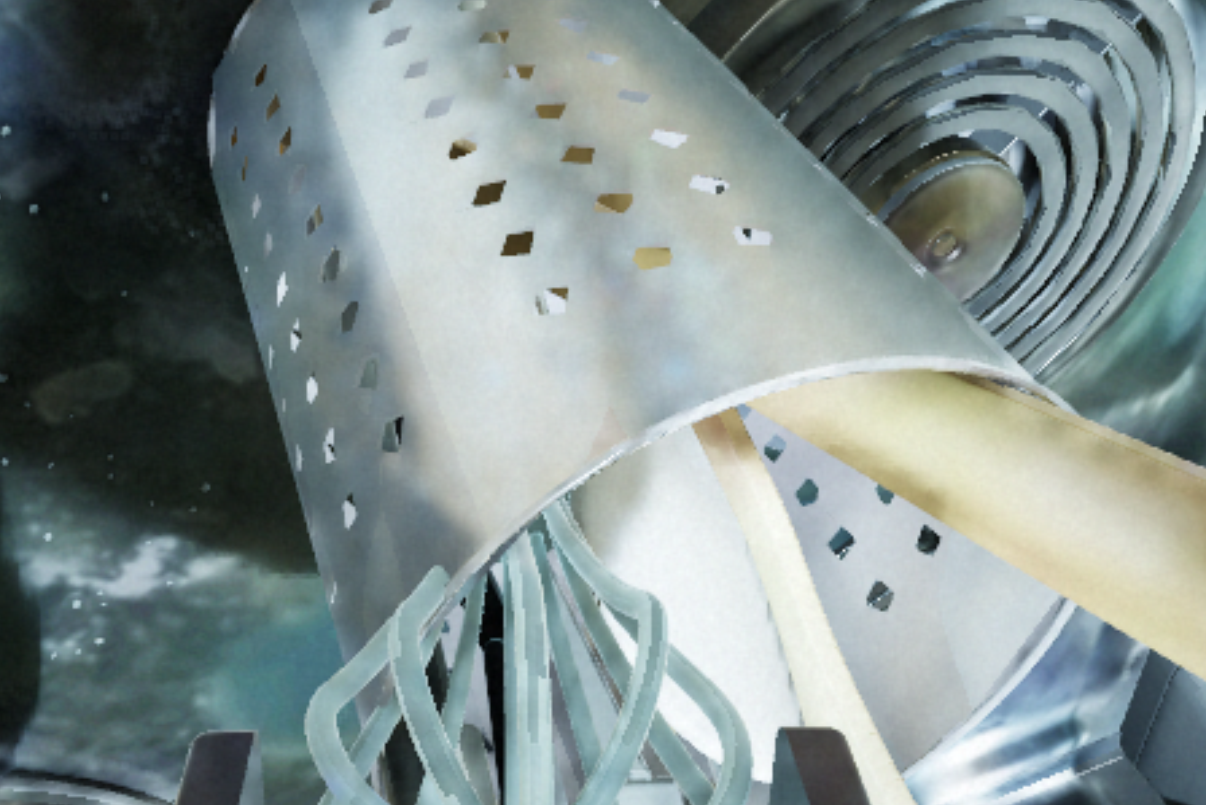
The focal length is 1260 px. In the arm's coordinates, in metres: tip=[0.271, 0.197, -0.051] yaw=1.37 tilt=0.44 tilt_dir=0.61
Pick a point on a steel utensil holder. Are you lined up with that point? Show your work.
Steel utensil holder: pixel (741, 332)
Going straight down, the gripper lands at: (439, 586)
Offset right in the picture ≈ 0.043 m
Offset up in the picture ≈ 0.030 m
Picture right, in the arm's axes = (cos(yaw), sin(yaw)) = (cos(1.37), sin(1.37)) = (0.199, 0.980)
Picture up, in the arm's axes = (-sin(yaw), cos(yaw)) = (-0.980, 0.199)
Move = offset right × picture right + offset up × picture up = 0.043 × (0.199, 0.980) + 0.030 × (-0.980, 0.199) = (-0.021, 0.048) m
Target = tip + move = (0.271, 0.197) + (-0.021, 0.048) = (0.250, 0.245) m
Length of the move = √((-0.021)² + 0.048²) = 0.052 m
Lined up (within 0.02 m)? 0.052 ≥ 0.02, so no
